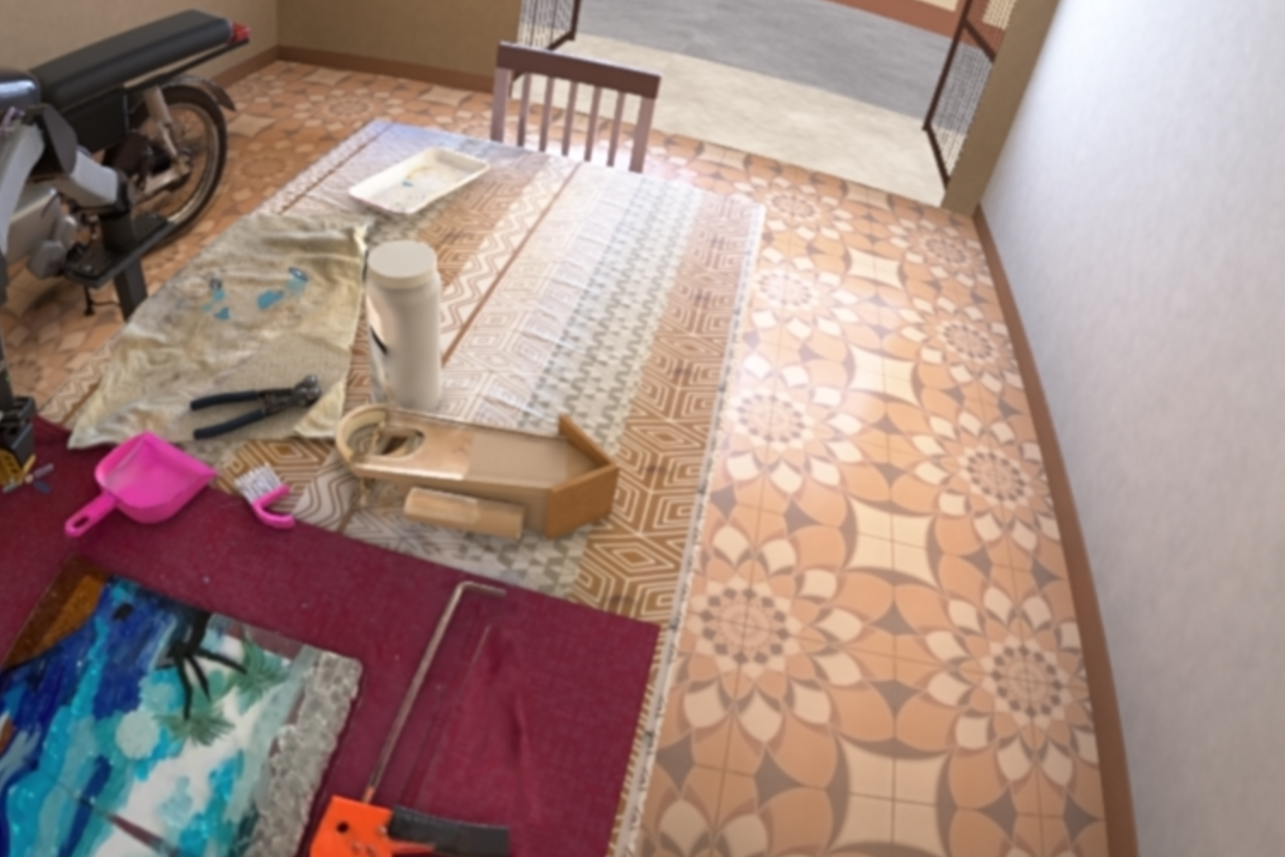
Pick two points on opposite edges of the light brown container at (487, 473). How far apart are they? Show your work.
Actual size ~ 29.2 cm
Edges: (353, 467), (617, 480)
Size in pixels = sqrt((617 - 353)**2 + (480 - 467)**2) = 264 px
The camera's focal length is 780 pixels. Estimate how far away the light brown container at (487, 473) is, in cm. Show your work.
Distance from the camera = focal length * actual size / size in pixels = 780 * 29.2 / 264 = 86.3 cm
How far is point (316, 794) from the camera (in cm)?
56.7
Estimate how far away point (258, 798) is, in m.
0.541
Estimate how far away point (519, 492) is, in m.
0.806
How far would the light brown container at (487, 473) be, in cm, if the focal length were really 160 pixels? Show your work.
Distance from the camera = focal length * actual size / size in pixels = 160 * 29.2 / 264 = 17.7 cm
